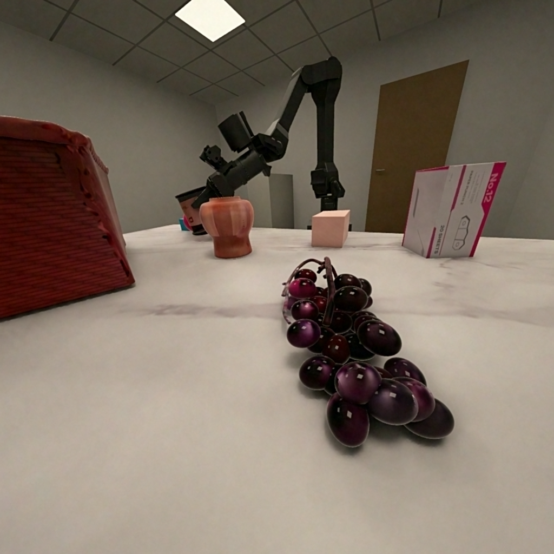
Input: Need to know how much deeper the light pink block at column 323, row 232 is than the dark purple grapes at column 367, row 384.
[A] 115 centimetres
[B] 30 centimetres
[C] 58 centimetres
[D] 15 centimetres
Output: [B] 30 centimetres
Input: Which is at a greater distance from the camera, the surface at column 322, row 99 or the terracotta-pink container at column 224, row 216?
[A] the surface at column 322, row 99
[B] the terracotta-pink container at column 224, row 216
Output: [A] the surface at column 322, row 99
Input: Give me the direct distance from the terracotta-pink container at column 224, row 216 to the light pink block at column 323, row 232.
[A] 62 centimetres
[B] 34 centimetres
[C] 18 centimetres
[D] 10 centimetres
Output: [C] 18 centimetres
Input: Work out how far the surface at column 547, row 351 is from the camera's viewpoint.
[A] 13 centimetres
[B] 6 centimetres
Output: [A] 13 centimetres
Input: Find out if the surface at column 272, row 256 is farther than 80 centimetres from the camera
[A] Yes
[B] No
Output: [B] No
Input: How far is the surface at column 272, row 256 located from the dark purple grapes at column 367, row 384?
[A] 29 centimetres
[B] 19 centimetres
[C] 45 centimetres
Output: [A] 29 centimetres
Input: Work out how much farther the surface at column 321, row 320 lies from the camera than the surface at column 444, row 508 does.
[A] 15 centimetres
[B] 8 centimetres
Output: [B] 8 centimetres
